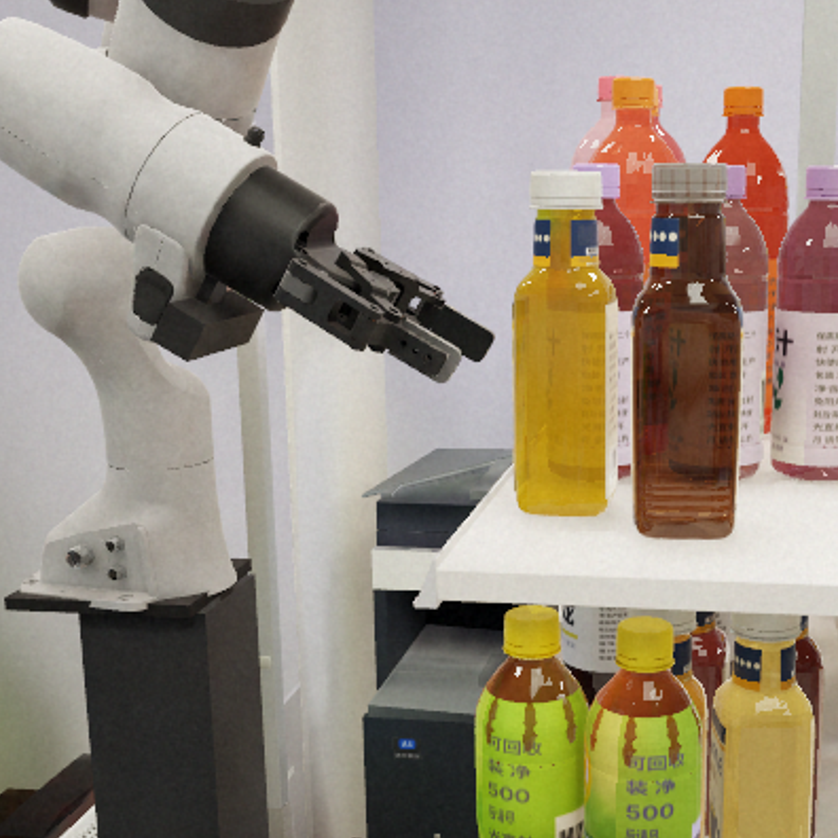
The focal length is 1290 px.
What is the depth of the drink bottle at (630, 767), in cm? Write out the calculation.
True span ≈ 6.4 cm
Opposite edges: (584, 767), (702, 767)
Apparent span = 702 - 584 = 118 px
Depth = focal length × true span / apparent span = 1290 × 6.4 / 118 = 70.0 cm
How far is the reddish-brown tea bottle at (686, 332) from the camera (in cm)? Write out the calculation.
True span ≈ 18.1 cm
Opposite edges: (686, 203), (686, 539)
Apparent span = 539 - 203 = 336 px
Depth = focal length × true span / apparent span = 1290 × 18.1 / 336 = 69.5 cm
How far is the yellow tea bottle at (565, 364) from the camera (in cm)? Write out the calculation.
True span ≈ 17.8 cm
Opposite edges: (565, 207), (565, 516)
Apparent span = 516 - 207 = 309 px
Depth = focal length × true span / apparent span = 1290 × 17.8 / 309 = 74.3 cm
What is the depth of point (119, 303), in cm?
127.3
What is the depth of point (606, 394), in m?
0.74
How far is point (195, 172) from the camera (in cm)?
72.5
